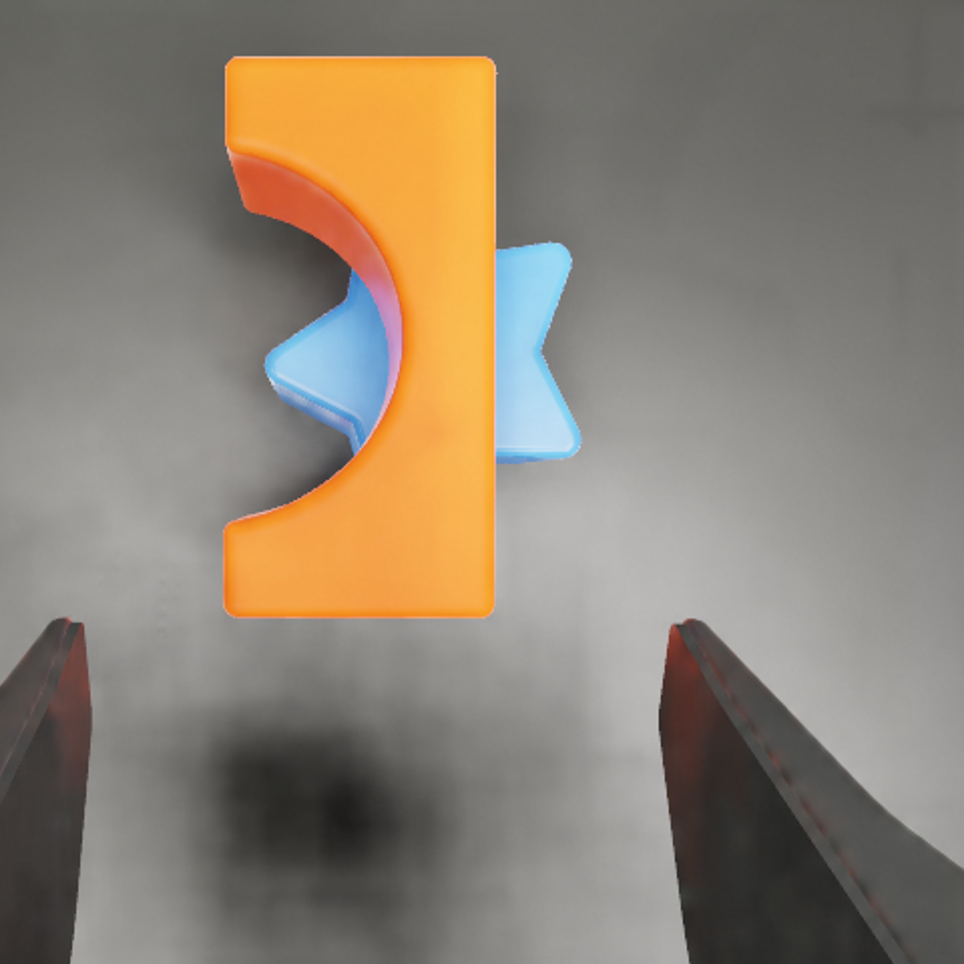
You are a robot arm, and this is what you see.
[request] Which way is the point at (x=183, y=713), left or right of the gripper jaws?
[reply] left
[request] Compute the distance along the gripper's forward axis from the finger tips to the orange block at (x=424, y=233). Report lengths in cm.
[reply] approximately 2.9 cm
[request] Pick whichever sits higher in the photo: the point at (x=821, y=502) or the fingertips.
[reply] the point at (x=821, y=502)
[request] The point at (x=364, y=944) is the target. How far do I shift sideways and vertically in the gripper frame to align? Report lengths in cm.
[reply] 0.2 cm to the right and 8.6 cm down
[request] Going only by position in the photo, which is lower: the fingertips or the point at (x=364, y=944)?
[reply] the point at (x=364, y=944)
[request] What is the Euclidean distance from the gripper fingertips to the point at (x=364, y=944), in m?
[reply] approximately 0.101 m
